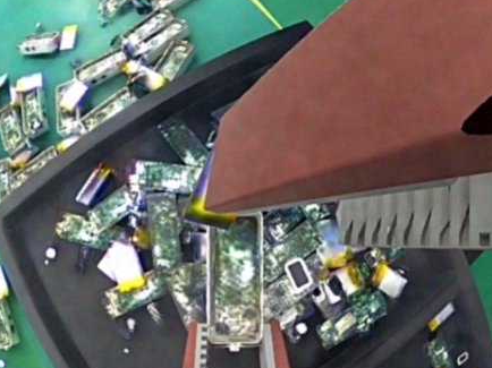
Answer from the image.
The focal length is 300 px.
### Tell me if the tool tip is pointed at the board at pixel [154, 230] with no more than 2 cm of miss. Yes or no?
no

### Q: how far are the fingertips from the open electronic assembly at pixel [141, 28] (cm)?
30.2 cm

### how far do the fingers have to go forward to get to the board at pixel [154, 230]
(in cm)
7.3 cm

